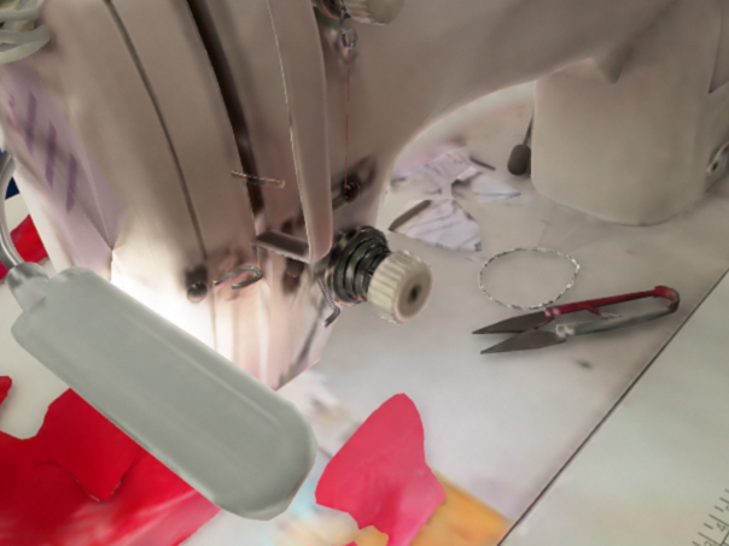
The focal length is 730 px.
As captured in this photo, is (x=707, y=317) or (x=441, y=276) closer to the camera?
(x=707, y=317)

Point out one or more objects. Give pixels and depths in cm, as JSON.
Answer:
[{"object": "tension knob", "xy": [388, 298], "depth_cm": 20.8}, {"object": "thread snips", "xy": [530, 336], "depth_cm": 35.9}, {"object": "white scrap", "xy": [455, 232], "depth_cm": 44.2}]

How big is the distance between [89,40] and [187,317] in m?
0.074

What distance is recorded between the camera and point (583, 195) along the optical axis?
0.434 metres

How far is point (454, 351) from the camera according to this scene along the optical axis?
0.361 metres

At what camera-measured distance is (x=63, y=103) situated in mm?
170

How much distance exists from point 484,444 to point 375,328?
0.093 m

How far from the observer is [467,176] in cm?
49.0

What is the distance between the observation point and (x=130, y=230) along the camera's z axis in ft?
0.600

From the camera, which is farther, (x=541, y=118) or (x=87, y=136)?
(x=541, y=118)

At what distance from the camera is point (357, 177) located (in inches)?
8.58

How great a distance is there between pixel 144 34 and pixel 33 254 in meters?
0.342

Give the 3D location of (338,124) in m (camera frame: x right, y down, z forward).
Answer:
(-0.007, -0.042, 0.204)

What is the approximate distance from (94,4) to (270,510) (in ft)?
0.376

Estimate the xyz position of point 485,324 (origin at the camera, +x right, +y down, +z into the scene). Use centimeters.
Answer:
(6.3, 2.7, 37.4)

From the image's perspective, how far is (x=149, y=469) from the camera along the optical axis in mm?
318

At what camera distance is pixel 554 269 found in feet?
1.329

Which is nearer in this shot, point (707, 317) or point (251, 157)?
point (251, 157)
